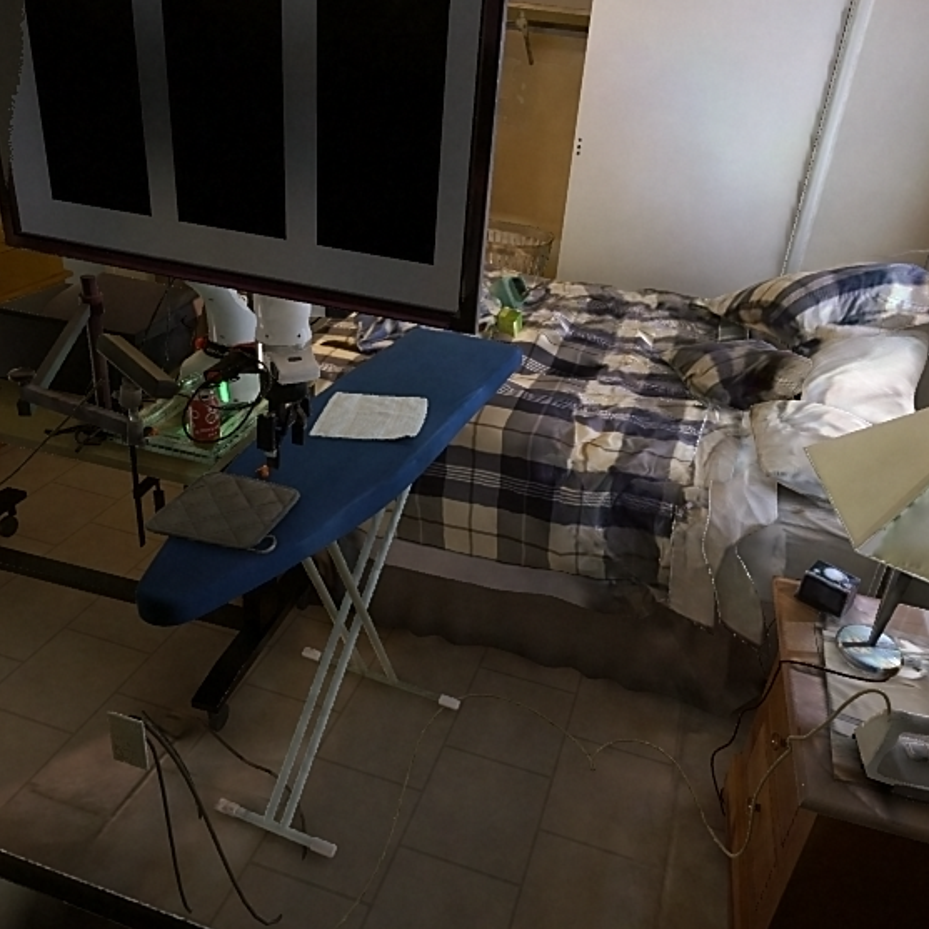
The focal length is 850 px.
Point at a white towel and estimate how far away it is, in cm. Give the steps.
Pixel: (402, 411)
Edges: (320, 413), (423, 420)
Apparent size = √((423 − 320)² + (420 − 413)²) = 103 px
Actual size ≈ 23.3 cm
Depth = focal length × actual size ÷ apparent size = 850 × 23.3 ÷ 103 = 192.3 cm
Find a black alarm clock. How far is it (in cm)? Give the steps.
Pixel: (828, 592)
Edges: (802, 576), (853, 602)
Apparent size = √((853 − 802)² + (602 − 576)²) = 57 px
Actual size ≈ 11.9 cm
Depth = focal length × actual size ÷ apparent size = 850 × 11.9 ÷ 57 = 177.5 cm
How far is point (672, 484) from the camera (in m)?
2.245
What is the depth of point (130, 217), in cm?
105.1
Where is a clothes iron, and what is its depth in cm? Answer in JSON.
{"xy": [926, 784], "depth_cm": 139.6}
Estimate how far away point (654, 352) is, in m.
2.986
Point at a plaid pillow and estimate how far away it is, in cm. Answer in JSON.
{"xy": [794, 334], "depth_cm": 285.1}
